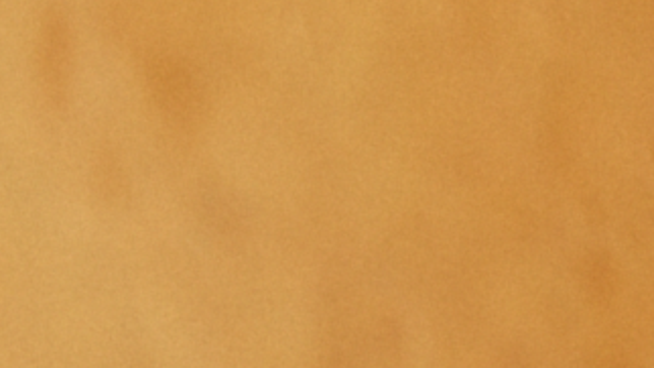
As seen in the photo, which lies farther from the camera: the point at <5, 37> or the point at <494, 88>? The point at <494, 88>.
Estimate the distance from the camera to the point at <594, 47>. Roughly is fine. About 27cm.
Kindly provide the distance between the point at <5, 37> and the point at <202, 70>. Roughly is fine. About 3cm.
depth of the point at <336, 94>
Roughly is fine. About 25cm.
Checking: how far is the point at <397, 112> from my camera right now? Roughly is fine. About 25cm.
What's the distance from my viewpoint to the point at <161, 43>? Roughly is fine. About 23cm.
